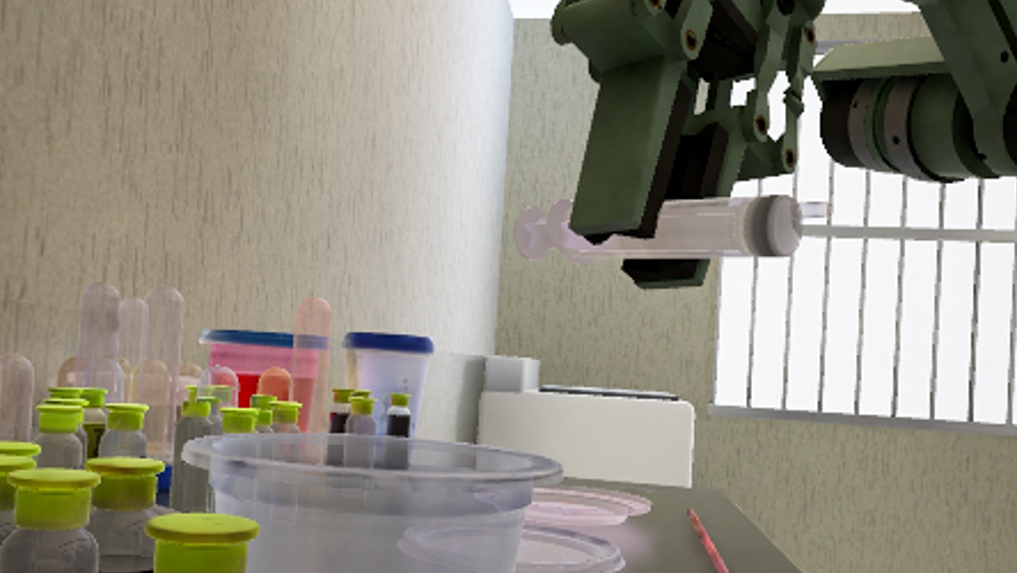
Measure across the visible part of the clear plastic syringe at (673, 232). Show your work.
True size ≈ 1.6 cm
Edges: (672, 201), (674, 258)
Apparent size = √((674 - 672)² + (258 - 201)²) = 57 px
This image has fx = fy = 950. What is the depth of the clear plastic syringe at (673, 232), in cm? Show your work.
Distance from the camera = focal length × true size / apparent size = 950 × 1.6 / 57 = 26.7 cm
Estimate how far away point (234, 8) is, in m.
1.078
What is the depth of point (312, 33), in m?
1.346
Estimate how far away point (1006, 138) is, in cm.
50.4
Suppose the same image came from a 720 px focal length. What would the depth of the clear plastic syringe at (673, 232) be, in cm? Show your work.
Distance from the camera = focal length × true size / apparent size = 720 × 1.6 / 57 = 20.2 cm
